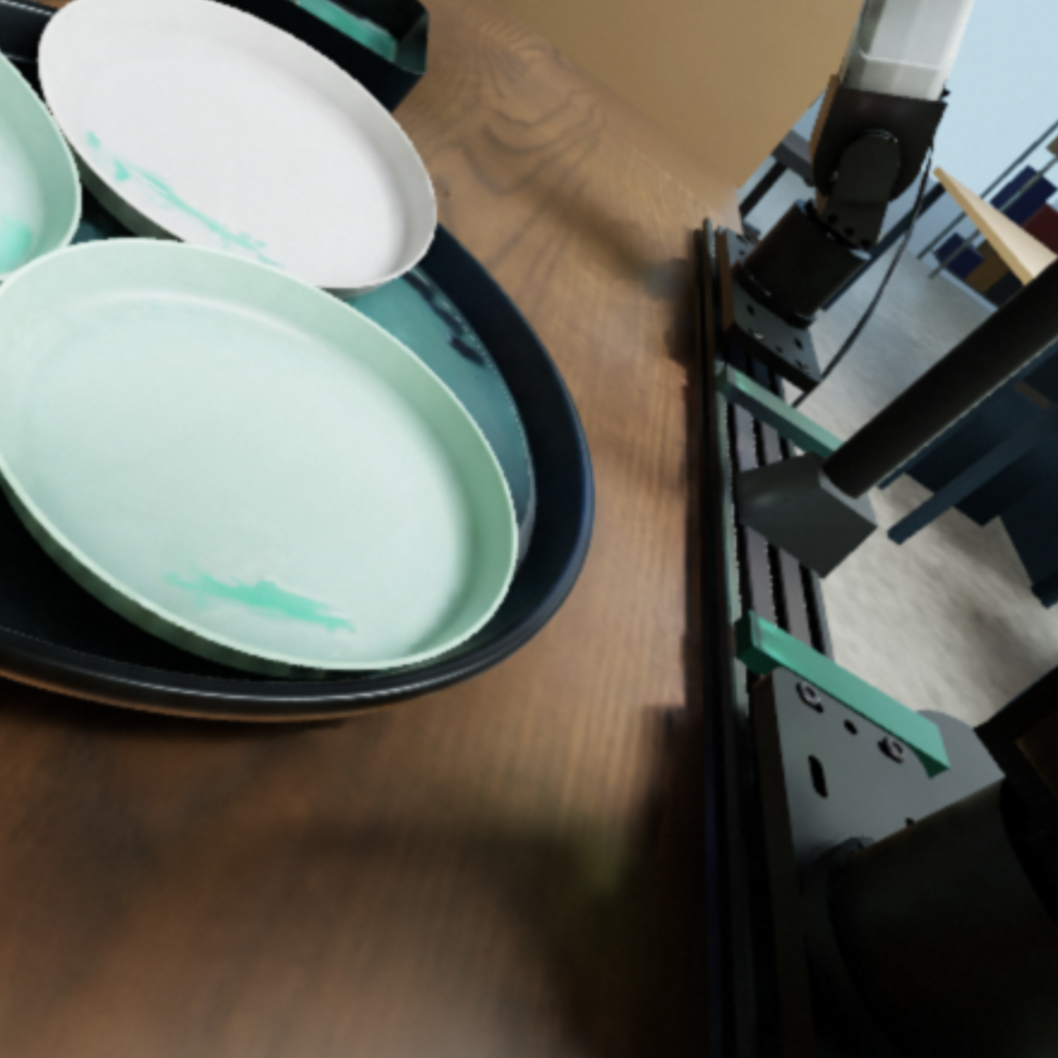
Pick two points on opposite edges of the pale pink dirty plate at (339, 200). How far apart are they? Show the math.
Real size ≈ 18.4 cm
Edges: (41, 77), (433, 199)
Size in pixels = √((433 − 41)² + (199 − 77)²) = 411 px
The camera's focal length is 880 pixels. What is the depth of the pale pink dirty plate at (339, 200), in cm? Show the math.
Depth = focal length × real size / size in pixels = 880 × 18.4 / 411 = 39.4 cm
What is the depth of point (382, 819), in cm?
24.2
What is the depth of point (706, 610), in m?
0.387
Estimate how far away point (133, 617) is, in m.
0.227
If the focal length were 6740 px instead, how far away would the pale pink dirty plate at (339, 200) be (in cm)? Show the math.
Depth = focal length × real size / size in pixels = 6740 × 18.4 / 411 = 301.7 cm
